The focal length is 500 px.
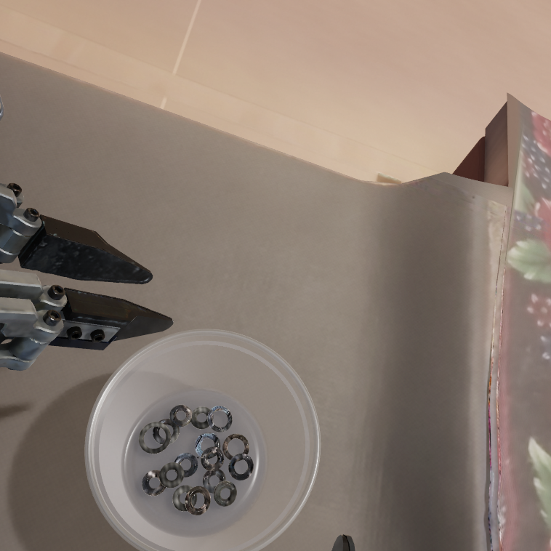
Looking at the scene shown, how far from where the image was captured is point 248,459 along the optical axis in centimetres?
31.8

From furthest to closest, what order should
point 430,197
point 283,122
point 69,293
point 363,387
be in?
point 283,122 > point 430,197 > point 363,387 > point 69,293

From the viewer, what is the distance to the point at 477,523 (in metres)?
0.310

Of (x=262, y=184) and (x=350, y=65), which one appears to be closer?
(x=262, y=184)

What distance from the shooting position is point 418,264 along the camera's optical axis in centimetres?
44.4

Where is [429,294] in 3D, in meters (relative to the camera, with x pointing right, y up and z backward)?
(0.134, -0.017, -0.426)

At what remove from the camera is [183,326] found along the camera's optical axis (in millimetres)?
362

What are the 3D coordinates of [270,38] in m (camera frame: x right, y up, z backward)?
(-0.006, 0.385, -0.830)

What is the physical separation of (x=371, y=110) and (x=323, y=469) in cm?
62.6

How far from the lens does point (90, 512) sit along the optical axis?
0.957ft

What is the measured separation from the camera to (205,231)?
1.336ft

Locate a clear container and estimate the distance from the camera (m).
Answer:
[206, 372], 0.326 m

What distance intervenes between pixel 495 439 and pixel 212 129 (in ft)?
1.139

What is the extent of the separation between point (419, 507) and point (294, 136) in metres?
0.543

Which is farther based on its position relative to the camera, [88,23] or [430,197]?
[88,23]

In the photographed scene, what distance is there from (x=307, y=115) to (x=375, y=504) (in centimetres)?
58.3

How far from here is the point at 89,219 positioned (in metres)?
0.388

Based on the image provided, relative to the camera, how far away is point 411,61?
0.900 metres
